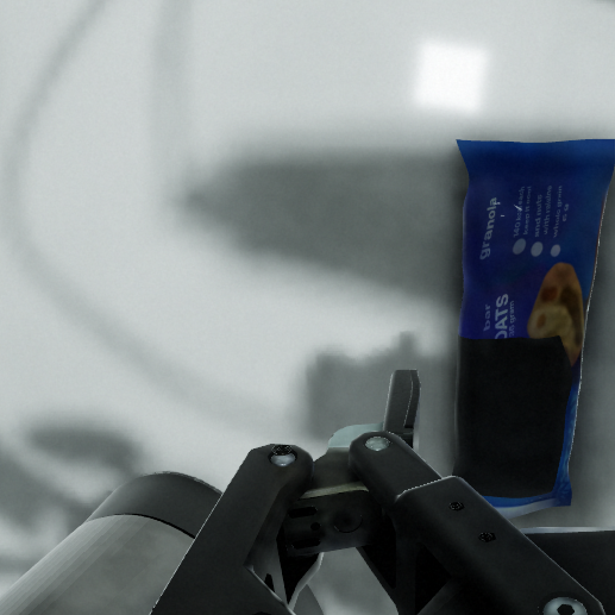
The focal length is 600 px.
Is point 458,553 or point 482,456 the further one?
point 482,456

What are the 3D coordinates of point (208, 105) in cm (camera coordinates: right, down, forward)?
(-3.6, -7.0, 20.1)

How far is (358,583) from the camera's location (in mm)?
248

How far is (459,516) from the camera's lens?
86mm

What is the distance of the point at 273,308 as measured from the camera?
0.218 m

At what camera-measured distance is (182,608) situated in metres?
0.077

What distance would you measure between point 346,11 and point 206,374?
0.464 ft

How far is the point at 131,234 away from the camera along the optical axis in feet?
0.724

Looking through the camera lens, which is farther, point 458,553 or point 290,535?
point 290,535

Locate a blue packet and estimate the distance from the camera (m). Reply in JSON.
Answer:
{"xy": [541, 242], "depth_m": 0.180}

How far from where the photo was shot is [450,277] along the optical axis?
0.202 metres

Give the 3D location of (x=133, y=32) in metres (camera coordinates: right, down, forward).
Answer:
(-0.065, -0.099, 0.199)

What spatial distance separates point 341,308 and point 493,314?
0.053 m

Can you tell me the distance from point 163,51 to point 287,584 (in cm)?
17.6

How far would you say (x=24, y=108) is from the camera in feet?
0.705

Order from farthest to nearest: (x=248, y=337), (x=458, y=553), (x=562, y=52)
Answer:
(x=248, y=337) > (x=562, y=52) > (x=458, y=553)

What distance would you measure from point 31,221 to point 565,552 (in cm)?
22.3

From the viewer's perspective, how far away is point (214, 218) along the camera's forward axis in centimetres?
21.2
